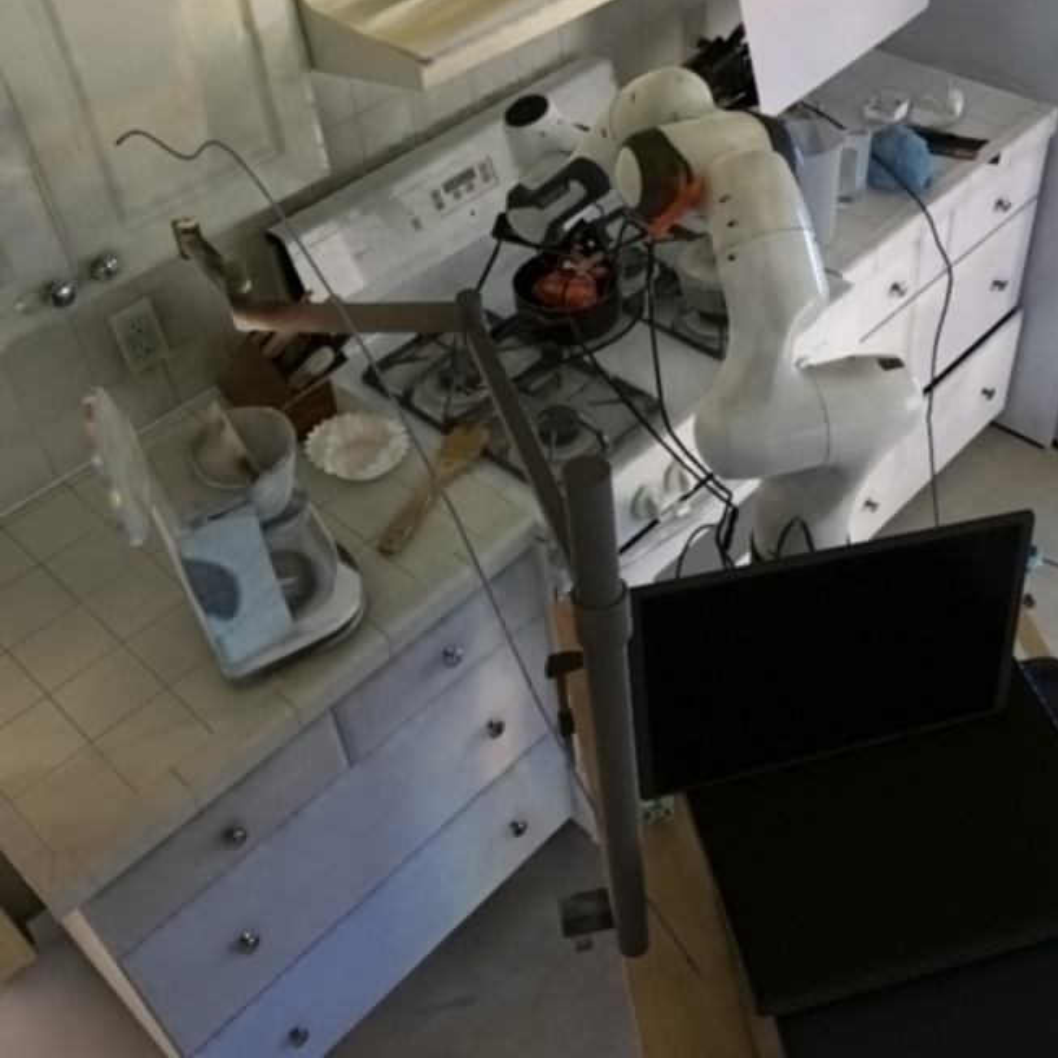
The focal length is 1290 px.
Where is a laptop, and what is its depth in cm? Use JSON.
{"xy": [872, 661], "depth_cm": 117.2}
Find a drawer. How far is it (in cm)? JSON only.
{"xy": [972, 410], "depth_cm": 303.9}
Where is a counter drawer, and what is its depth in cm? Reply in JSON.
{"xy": [412, 922], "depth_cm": 213.7}
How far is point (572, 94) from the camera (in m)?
2.330
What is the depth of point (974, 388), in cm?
297.9
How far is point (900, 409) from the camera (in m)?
1.370
